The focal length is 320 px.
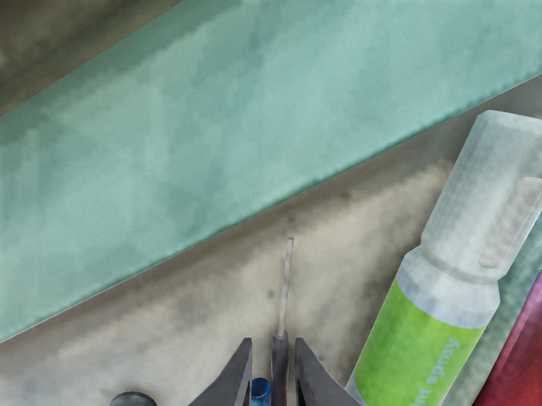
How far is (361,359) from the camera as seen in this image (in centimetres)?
12.0

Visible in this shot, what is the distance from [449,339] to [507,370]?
30mm

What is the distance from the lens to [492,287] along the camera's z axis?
0.095 metres

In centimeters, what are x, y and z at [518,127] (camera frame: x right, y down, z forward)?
(6.3, -1.9, 8.2)

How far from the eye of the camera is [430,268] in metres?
0.099

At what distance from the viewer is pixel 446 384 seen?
0.102 m

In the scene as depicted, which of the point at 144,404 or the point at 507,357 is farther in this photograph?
the point at 144,404

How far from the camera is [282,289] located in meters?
0.123

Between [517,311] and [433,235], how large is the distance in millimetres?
37

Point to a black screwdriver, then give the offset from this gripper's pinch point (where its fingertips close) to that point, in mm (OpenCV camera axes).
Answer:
[276,387], offset (1, 18, 5)

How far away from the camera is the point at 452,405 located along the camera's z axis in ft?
0.393

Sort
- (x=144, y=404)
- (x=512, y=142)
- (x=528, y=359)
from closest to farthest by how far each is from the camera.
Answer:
1. (x=512, y=142)
2. (x=528, y=359)
3. (x=144, y=404)

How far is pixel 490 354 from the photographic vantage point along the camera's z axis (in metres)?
0.108

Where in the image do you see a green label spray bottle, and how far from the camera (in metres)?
(426,360), 0.099 metres

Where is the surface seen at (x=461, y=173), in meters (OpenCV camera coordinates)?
(0.056, -0.009, 0.093)

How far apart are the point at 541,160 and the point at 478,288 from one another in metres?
0.039

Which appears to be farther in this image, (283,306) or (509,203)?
(283,306)

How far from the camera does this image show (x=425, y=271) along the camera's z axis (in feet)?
0.326
